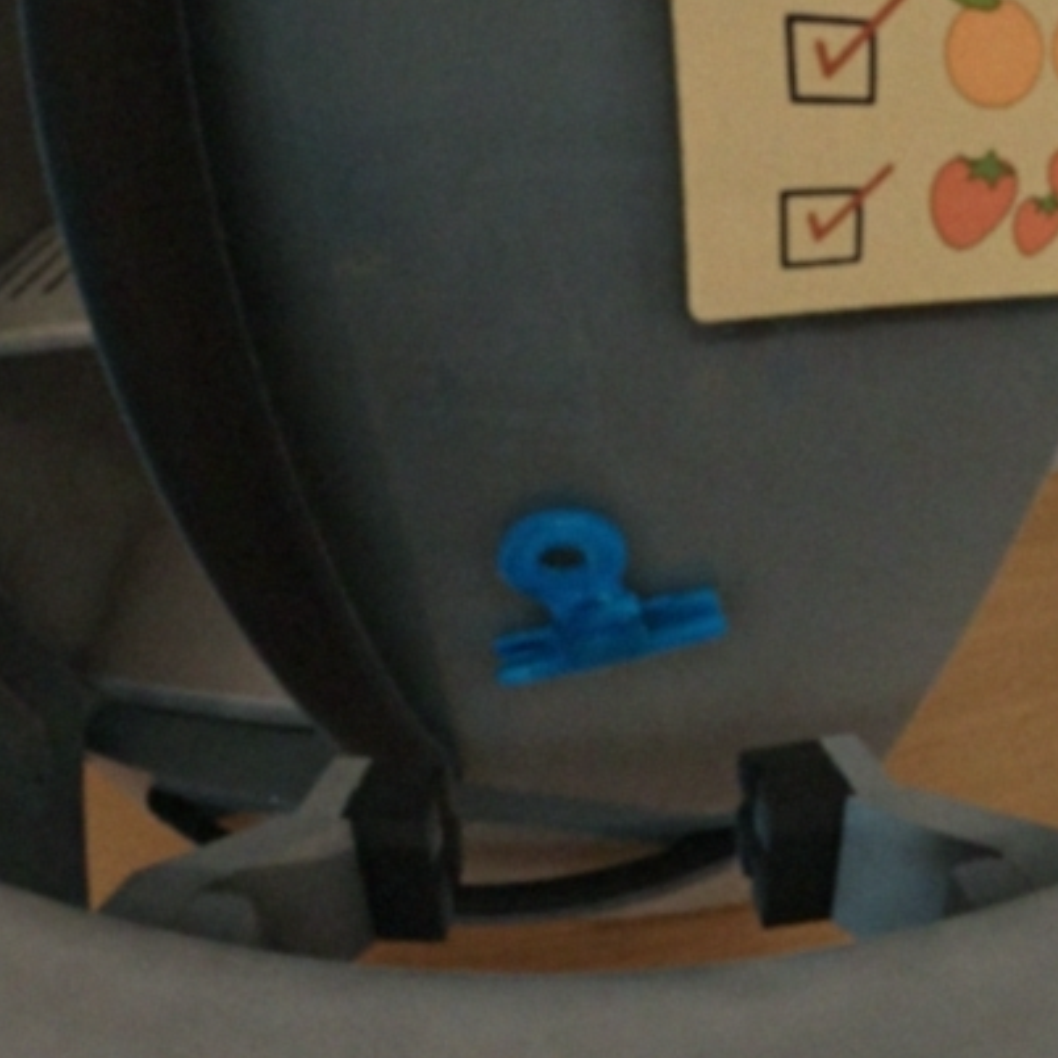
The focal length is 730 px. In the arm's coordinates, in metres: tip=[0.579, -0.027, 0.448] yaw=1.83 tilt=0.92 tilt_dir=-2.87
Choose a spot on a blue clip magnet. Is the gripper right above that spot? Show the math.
Blue clip magnet: pixel (609, 614)
Where the gripper would land: (613, 1013)
Offset right in the image ≈ 0.003 m
Offset up in the image ≈ 0.051 m
Image right, in the arm's axes = (cos(yaw), sin(yaw)) = (cos(1.83), sin(1.83)) = (-0.256, 0.967)
Image up, in the arm's axes = (-sin(yaw), cos(yaw)) = (-0.967, -0.256)
Move = offset right × image right + offset up × image up = 0.003 × (-0.256, 0.967) + 0.051 × (-0.967, -0.256) = (-0.050, -0.010) m
Goal = tip + move = (0.579, -0.027) + (-0.050, -0.010) = (0.529, -0.037) m
Length of the move = √((-0.050)² + (-0.010)²) = 0.051 m
Lined up (within 0.02 m)? 0.051 ≥ 0.02, so no
